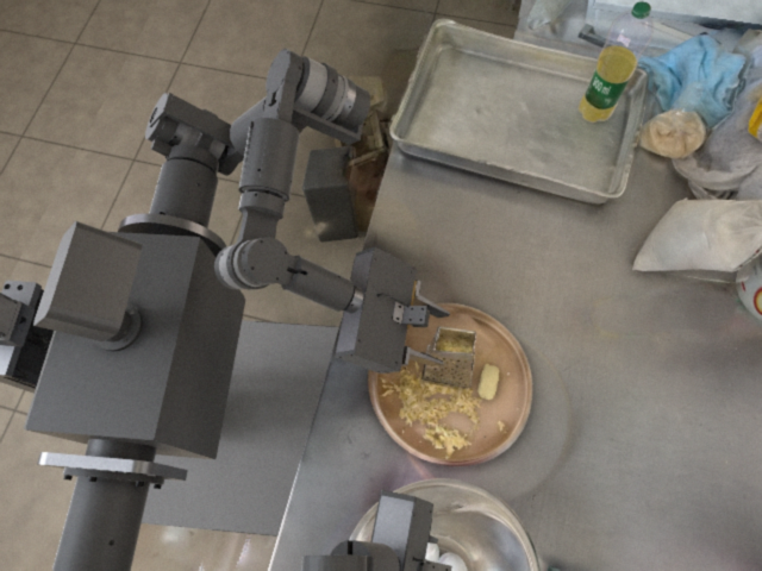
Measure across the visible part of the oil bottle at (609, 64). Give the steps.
Real span ≈ 7.1 cm
Edge pixels: (597, 58), (632, 75)
Span in the image = √((632 − 597)² + (75 − 58)²) = 39 px
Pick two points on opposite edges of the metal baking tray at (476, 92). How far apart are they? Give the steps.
Real span ≈ 46.7 cm
Edge pixels: (409, 83), (637, 140)
Span in the image = √((637 − 409)² + (140 − 83)²) = 235 px
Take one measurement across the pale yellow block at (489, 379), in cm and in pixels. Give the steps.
Real span ≈ 5.6 cm
Edge pixels: (485, 398), (492, 366)
Span in the image = √((492 − 485)² + (398 − 366)²) = 33 px
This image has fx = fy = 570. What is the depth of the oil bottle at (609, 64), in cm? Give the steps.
Distance from the camera = focal length × real span ÷ span in the image = 570 × 7.1 ÷ 39 = 103.8 cm
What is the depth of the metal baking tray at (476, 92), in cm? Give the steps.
Distance from the camera = focal length × real span ÷ span in the image = 570 × 46.7 ÷ 235 = 113.3 cm
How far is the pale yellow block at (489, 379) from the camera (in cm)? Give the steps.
Distance from the camera = focal length × real span ÷ span in the image = 570 × 5.6 ÷ 33 = 96.7 cm
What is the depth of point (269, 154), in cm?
72.2
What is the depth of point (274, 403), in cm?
150.7
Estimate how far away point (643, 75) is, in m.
1.160
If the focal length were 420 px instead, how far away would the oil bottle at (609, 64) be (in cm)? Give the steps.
Distance from the camera = focal length × real span ÷ span in the image = 420 × 7.1 ÷ 39 = 76.5 cm
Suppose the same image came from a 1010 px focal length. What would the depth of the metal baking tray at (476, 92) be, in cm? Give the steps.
Distance from the camera = focal length × real span ÷ span in the image = 1010 × 46.7 ÷ 235 = 200.7 cm
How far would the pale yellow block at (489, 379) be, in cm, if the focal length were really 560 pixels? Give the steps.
Distance from the camera = focal length × real span ÷ span in the image = 560 × 5.6 ÷ 33 = 95.0 cm
